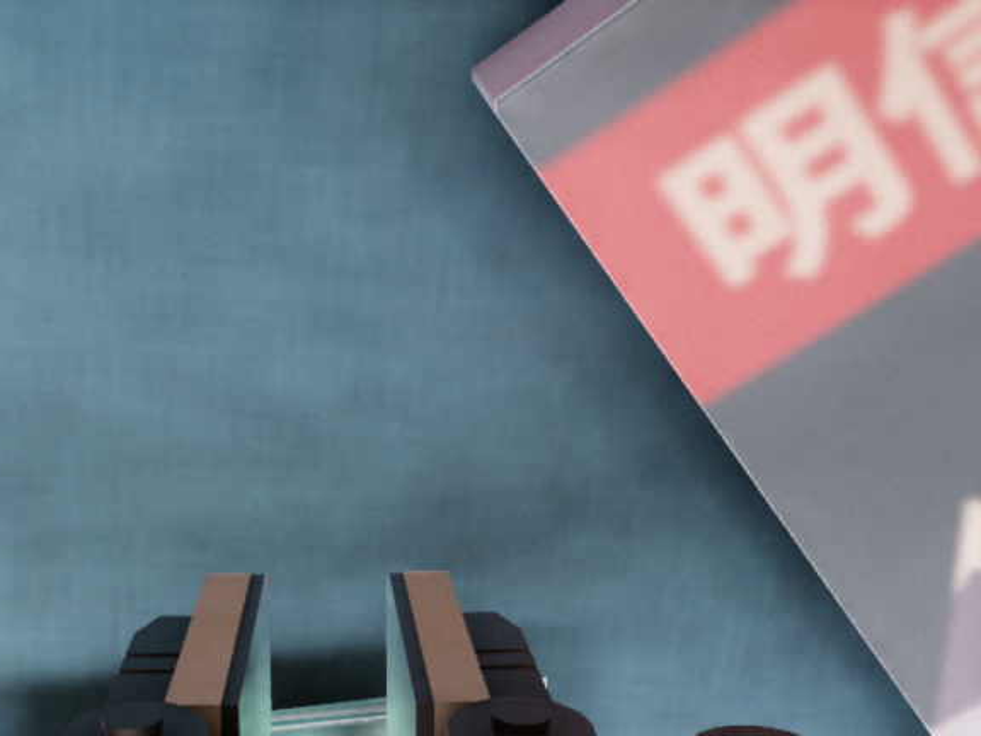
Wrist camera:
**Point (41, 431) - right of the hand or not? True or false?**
false

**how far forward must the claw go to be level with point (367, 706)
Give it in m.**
About 0.038 meters, forward only.

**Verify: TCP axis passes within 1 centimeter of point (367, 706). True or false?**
false

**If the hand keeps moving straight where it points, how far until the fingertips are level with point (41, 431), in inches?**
1.8 inches forward.

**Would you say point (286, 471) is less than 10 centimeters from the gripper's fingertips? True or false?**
true

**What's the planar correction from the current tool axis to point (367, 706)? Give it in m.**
Move 0.006 meters right and 0.021 meters down.

